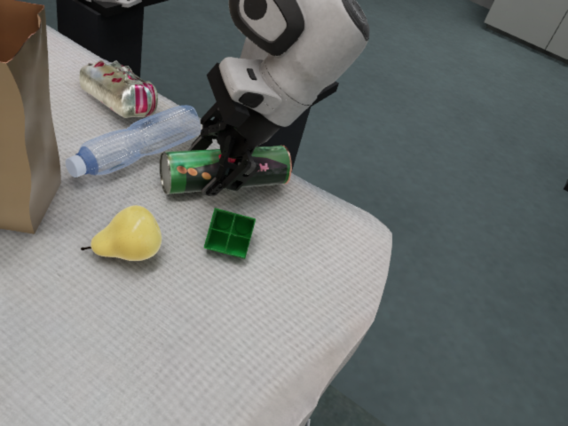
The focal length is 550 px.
- camera-to-green container at [228, 226] distance: 80cm.
- the surface at [264, 232] ↔ the water bottle at [184, 122] distance: 24cm.
- measured distance the green container at [228, 226] to the surface at [216, 414]: 28cm.
